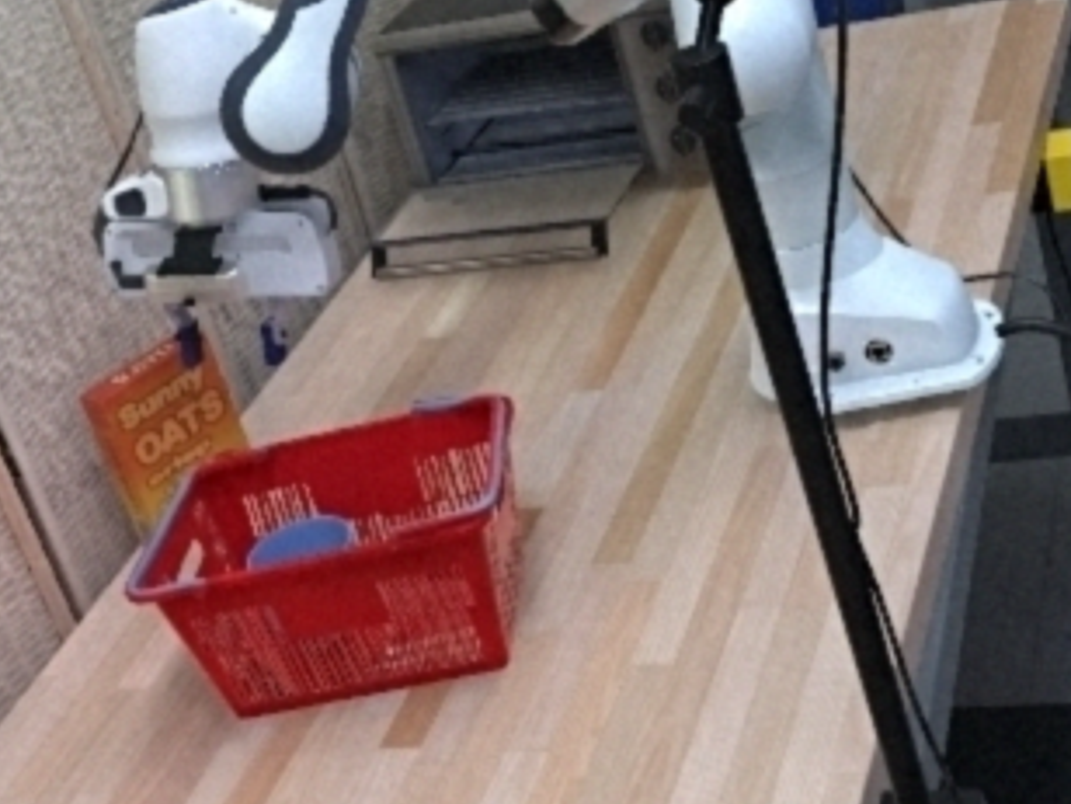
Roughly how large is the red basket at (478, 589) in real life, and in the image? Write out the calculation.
True size ≈ 31.8 cm
Edge pixels: (129, 599), (520, 523)
Apparent size = sqrt((520 - 129)^2 + (599 - 523)^2) = 398 px
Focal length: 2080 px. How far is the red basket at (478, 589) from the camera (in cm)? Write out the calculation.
Depth = focal length * true size / apparent size = 2080 * 31.8 / 398 = 166.2 cm
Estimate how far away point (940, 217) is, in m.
2.09
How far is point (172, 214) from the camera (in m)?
1.69
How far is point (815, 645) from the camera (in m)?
1.53
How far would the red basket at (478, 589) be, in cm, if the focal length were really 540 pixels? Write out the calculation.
Depth = focal length * true size / apparent size = 540 * 31.8 / 398 = 43.1 cm
